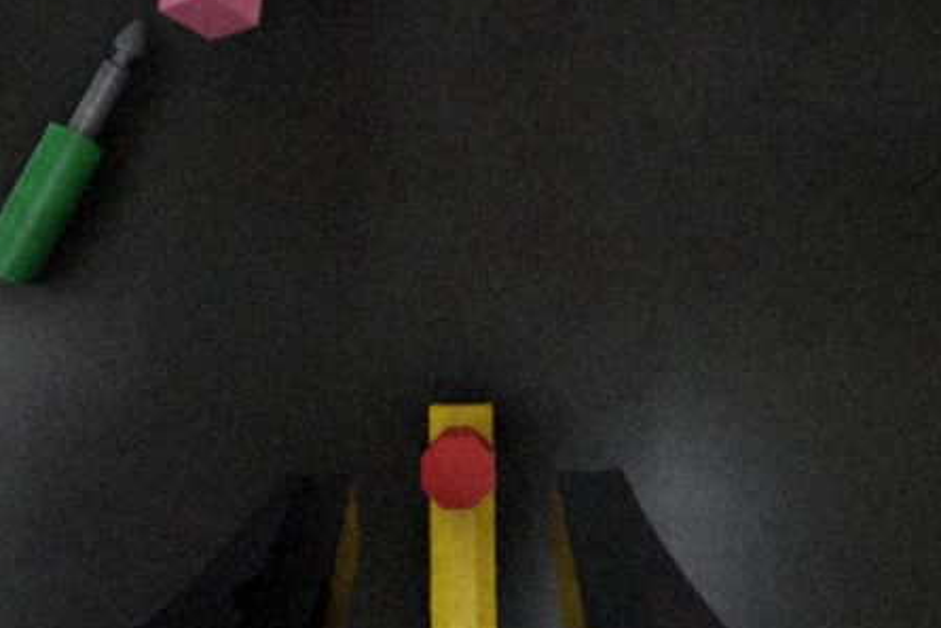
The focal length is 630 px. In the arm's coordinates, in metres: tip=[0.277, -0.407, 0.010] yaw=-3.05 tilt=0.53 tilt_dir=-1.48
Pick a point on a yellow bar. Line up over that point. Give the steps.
Yellow bar: at (464, 519)
Going straight down, the gripper lands at: (460, 482)
Offset right in the image ~ 0.001 m
Offset up in the image ~ -0.010 m
Image right, in the arm's axes = (cos(yaw), sin(yaw)) = (cos(-3.05), sin(-3.05)) = (-0.996, -0.091)
Image up, in the arm's axes = (-sin(yaw), cos(yaw)) = (0.091, -0.996)
Move = offset right * image right + offset up * image up = 0.001 * (-0.996, -0.091) + (-0.010) * (0.091, -0.996) = (-0.002, 0.010) m
Goal = tip + move = (0.277, -0.407) + (-0.002, 0.010) = (0.275, -0.397) m
Length of the move = sqrt((-0.002)**2 + 0.010**2) = 0.010 m
Lined up before the move (within 0.02 m)? 0.010 < 0.02, so yes
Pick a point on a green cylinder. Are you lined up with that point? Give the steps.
Green cylinder: at (58, 191)
Going straight down, the gripper lands at: (460, 482)
Offset right in the image ~ -0.113 m
Offset up in the image ~ 0.080 m
Image right, in the arm's axes = (cos(yaw), sin(yaw)) = (cos(-3.05), sin(-3.05)) = (-0.996, -0.091)
Image up, in the arm's axes = (-sin(yaw), cos(yaw)) = (0.091, -0.996)
Move = offset right * image right + offset up * image up = -0.113 * (-0.996, -0.091) + 0.080 * (0.091, -0.996) = (0.120, -0.069) m
Goal = tip + move = (0.277, -0.407) + (0.120, -0.069) = (0.397, -0.476) m
Length of the move = sqrt(0.120**2 + (-0.069)**2) = 0.138 m
Lined up (within 0.02 m)? 0.138 >= 0.02, so no
